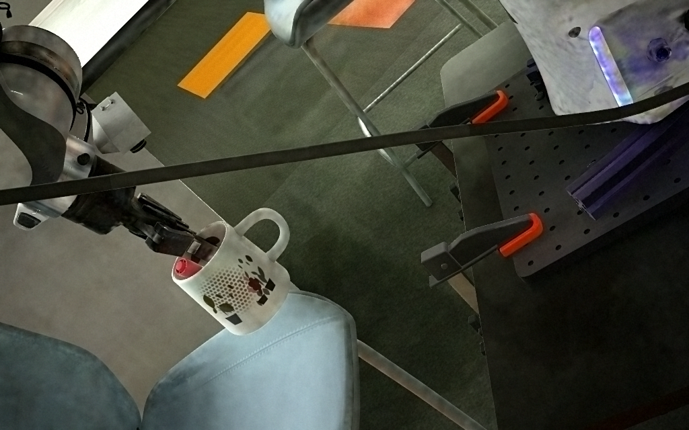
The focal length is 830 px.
### What is the depth value of the stool at x=296, y=31? Measure in centimeters. Return JSON.
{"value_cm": 200}

### What is the depth value of the white mug at x=258, y=282? Measure in centimeters. Return JSON.
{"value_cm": 92}

### What is the depth value of the spot at pixel x=52, y=123? Measure in centimeters. Return JSON.
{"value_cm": 72}

### What is the depth value of the spot at pixel x=121, y=231? Measure in centimeters. Return JSON.
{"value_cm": 196}

### What is the depth value of the spot at pixel x=583, y=173? Measure in centimeters. Return JSON.
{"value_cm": 66}

### What is the depth value of the spot at pixel x=545, y=177? Measure in centimeters. Return JSON.
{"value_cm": 73}

### If you measured straight from the white mug at x=258, y=282 to the spot at pixel x=583, y=173 with a ruler, what would you get? Measure in centimeters. Return JSON.
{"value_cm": 40}

